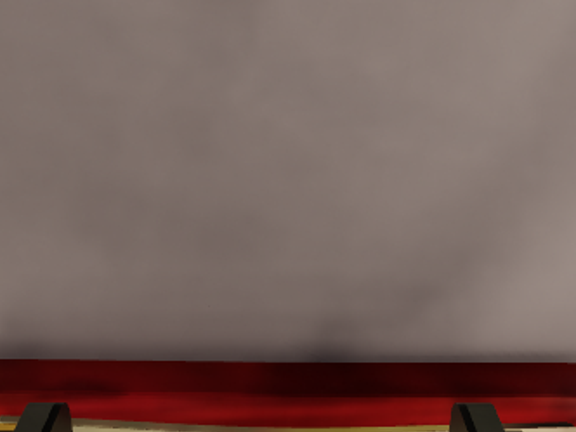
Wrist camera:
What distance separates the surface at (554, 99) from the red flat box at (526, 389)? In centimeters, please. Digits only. 7.2
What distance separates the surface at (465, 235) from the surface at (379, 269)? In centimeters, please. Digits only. 2.3
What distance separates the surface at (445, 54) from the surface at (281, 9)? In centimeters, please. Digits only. 3.7
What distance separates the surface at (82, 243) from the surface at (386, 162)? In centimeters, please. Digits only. 7.7
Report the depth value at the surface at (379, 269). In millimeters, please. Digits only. 190
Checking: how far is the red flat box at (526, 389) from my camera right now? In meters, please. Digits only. 0.190
